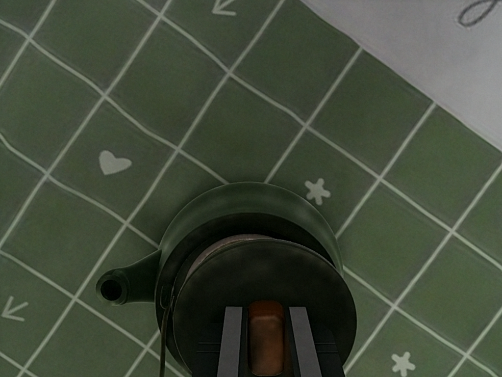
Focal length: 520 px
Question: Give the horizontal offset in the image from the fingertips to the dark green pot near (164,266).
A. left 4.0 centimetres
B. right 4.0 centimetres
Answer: A

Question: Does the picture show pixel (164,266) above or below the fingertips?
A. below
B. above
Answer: B

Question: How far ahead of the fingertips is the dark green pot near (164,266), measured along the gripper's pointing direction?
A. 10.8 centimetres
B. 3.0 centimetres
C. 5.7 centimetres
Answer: C

